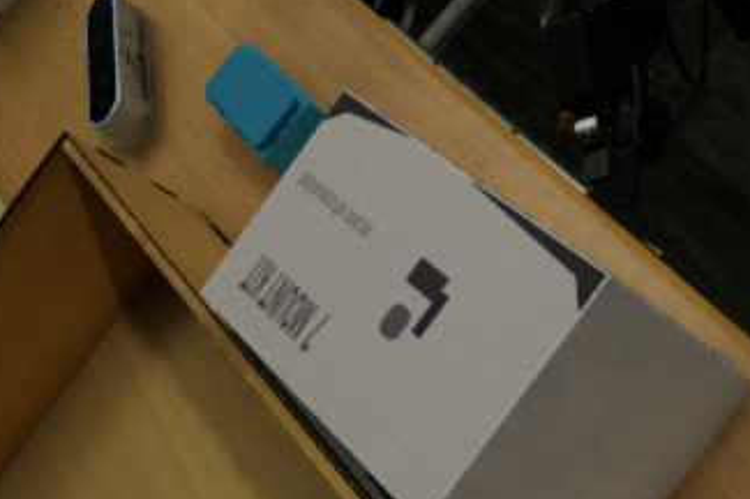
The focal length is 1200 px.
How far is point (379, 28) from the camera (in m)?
0.529
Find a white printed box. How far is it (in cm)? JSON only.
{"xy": [411, 375], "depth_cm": 32.6}
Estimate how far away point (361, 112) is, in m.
0.373
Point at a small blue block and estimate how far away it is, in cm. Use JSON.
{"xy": [291, 118], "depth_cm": 50.9}
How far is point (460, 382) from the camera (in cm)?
31.7
